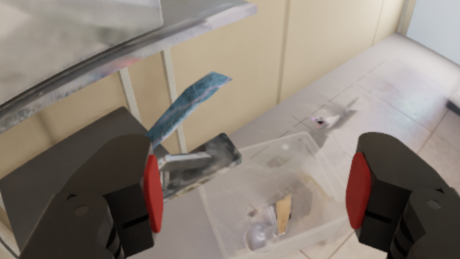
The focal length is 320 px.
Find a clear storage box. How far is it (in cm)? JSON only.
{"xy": [238, 197], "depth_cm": 132.6}
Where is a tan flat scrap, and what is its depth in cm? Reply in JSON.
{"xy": [285, 208], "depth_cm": 126.1}
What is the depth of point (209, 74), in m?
0.71
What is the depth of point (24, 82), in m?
0.41
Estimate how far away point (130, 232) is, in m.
0.13
